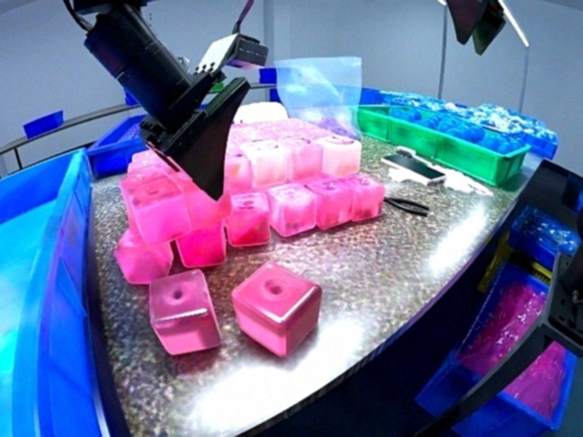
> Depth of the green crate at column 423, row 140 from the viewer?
The green crate at column 423, row 140 sits about 68.8 cm away.
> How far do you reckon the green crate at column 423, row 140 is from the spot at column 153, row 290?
Approximately 74.7 cm.
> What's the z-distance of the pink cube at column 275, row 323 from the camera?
Roughly 18.9 cm from the viewpoint.
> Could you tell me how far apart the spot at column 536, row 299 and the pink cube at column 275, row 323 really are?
Around 111.7 cm.
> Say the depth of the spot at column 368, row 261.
Estimated at 32.6 cm.
